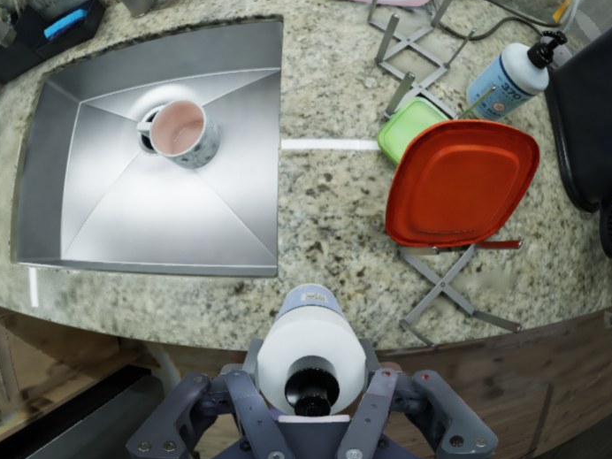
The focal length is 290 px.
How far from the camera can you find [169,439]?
7.9cm

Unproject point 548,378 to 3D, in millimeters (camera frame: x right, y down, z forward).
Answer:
(1460, 888, 1138)

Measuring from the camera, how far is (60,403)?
581 millimetres

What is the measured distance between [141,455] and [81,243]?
591 mm

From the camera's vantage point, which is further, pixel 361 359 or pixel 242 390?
pixel 361 359

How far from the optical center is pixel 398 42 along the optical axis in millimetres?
347

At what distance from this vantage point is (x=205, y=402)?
0.381ft

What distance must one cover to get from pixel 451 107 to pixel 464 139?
0.17m

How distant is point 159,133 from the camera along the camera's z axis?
438mm

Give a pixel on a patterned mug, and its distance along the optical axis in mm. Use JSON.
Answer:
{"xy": [191, 141], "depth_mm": 492}

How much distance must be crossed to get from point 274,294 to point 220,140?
1.039 ft

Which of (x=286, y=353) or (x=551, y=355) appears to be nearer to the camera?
(x=286, y=353)

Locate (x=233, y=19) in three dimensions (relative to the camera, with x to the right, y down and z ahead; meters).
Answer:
(-0.112, -0.326, 0.360)

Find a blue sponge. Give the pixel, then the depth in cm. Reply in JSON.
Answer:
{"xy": [75, 19], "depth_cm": 29.1}

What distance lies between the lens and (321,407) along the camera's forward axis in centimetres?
10.4

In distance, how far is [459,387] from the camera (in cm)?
115.0

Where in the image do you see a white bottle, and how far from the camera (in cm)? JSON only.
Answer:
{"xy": [302, 311], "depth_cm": 16.9}

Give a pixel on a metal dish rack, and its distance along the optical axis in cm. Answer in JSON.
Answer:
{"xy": [394, 19], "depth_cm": 25.1}

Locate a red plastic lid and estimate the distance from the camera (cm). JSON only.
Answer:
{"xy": [476, 189], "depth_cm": 25.0}

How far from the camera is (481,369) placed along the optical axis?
3.788 feet

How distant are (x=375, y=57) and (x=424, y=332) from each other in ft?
1.22

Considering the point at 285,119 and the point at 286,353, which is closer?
the point at 286,353
